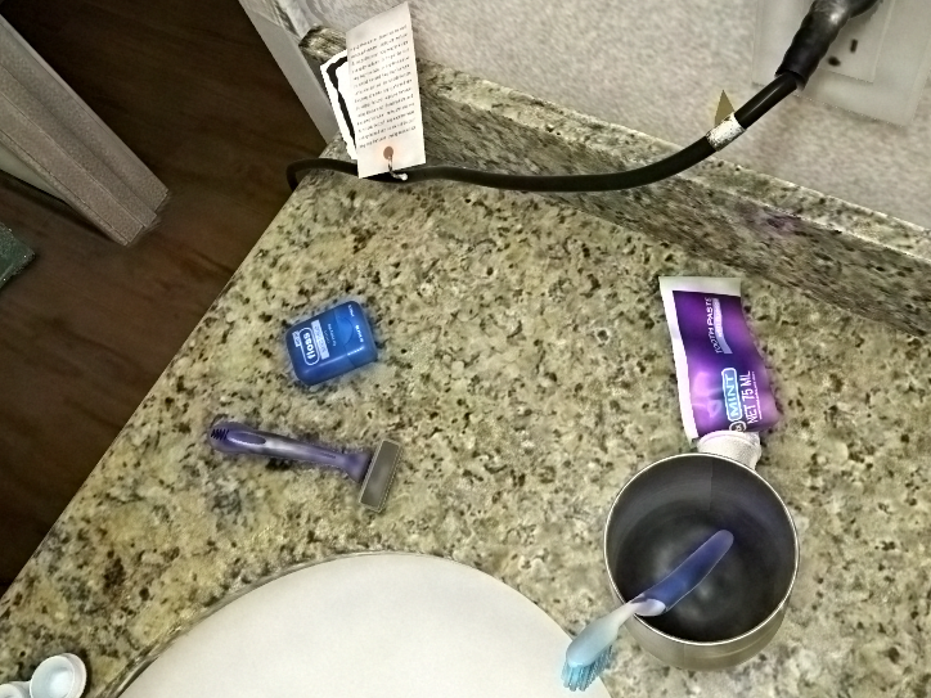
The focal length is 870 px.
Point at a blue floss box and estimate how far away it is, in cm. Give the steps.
Location: (331, 341)
Edges: (290, 359), (370, 328)
Span in the image = sqrt((370 - 290)**2 + (359 - 328)**2) = 86 px
Real span ~ 5.2 cm
Depth = focal length * real span / span in the image = 870 * 5.2 / 86 = 52.6 cm
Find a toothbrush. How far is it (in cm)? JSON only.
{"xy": [592, 657], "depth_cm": 28.3}
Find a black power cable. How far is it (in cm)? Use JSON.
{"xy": [381, 48], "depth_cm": 49.2}
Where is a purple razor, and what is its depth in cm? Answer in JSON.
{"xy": [255, 438], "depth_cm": 51.7}
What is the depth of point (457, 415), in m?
0.516
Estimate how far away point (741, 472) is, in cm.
37.2
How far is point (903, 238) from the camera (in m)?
0.427
